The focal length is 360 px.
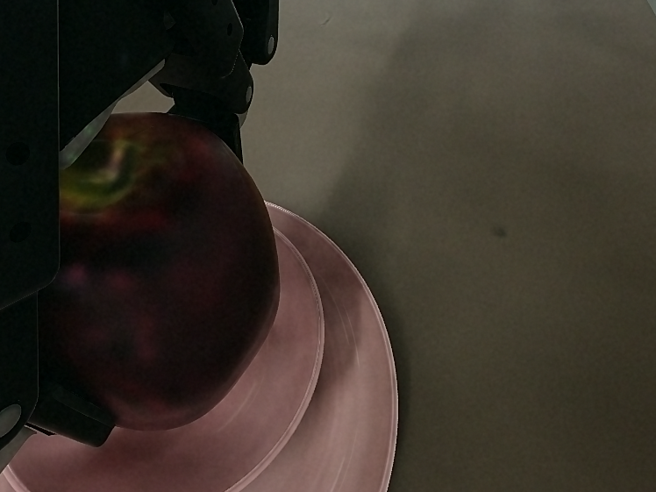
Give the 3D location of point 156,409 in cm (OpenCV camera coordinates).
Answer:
(-3.6, 3.2, 7.4)

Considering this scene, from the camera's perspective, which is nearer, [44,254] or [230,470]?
[44,254]

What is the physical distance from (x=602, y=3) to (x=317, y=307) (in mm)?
673

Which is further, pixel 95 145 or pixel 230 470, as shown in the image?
pixel 230 470

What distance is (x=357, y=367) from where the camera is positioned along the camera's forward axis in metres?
0.18

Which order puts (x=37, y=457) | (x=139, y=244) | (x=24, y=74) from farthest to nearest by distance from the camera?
(x=37, y=457)
(x=139, y=244)
(x=24, y=74)

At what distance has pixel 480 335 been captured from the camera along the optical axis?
0.714ft

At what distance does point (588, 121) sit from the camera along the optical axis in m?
0.35

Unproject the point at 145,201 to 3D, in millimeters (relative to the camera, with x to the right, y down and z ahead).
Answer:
(-34, -9, 61)

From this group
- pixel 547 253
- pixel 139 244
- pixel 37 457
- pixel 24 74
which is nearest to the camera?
pixel 24 74

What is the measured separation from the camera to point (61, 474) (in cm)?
11.8

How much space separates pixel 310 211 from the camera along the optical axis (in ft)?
0.81

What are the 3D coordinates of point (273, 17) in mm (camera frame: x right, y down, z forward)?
(-17, -67, 95)

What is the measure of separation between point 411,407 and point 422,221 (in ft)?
0.39

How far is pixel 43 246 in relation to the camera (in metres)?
0.04

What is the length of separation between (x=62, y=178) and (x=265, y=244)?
0.04 metres

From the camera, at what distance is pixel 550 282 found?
0.24m

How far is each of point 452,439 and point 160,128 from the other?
18.7 cm

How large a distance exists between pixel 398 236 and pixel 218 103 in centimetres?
17.5

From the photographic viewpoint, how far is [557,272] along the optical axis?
0.25 metres

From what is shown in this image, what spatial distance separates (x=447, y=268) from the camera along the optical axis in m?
0.24

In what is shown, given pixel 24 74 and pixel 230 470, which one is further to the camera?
pixel 230 470

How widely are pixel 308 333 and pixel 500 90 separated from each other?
1.113ft
